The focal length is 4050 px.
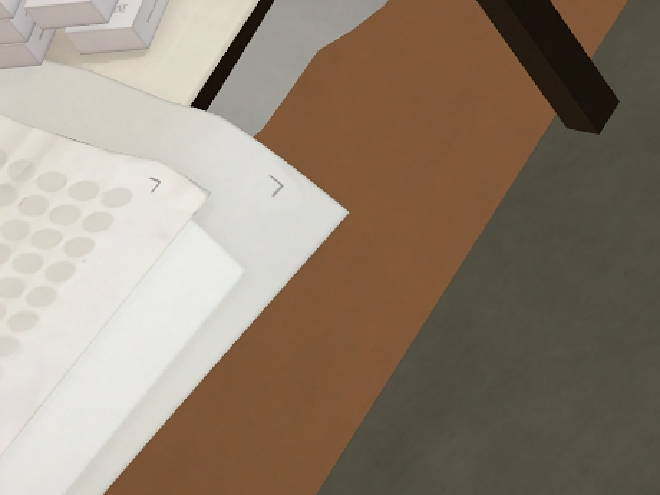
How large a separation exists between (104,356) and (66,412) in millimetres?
40

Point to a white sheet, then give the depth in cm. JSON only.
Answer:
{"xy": [29, 458], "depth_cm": 228.8}

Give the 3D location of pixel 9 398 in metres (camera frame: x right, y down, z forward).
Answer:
(-0.183, 0.086, 2.309)

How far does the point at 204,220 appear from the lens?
2351mm

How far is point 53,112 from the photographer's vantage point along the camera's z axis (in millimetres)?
2460

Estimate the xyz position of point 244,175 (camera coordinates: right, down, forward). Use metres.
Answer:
(-0.050, -0.042, 2.361)

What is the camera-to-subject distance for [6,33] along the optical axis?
2.479 metres

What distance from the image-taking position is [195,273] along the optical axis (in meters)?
2.331

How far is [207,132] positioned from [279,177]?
54mm

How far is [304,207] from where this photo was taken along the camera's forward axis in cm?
235.4

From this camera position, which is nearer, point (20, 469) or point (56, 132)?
point (20, 469)

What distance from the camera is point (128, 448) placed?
2293 millimetres

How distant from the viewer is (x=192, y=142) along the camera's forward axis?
2381 mm

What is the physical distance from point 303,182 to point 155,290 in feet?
0.360

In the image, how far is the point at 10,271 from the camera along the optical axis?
2.375 meters

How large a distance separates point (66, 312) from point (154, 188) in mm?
92
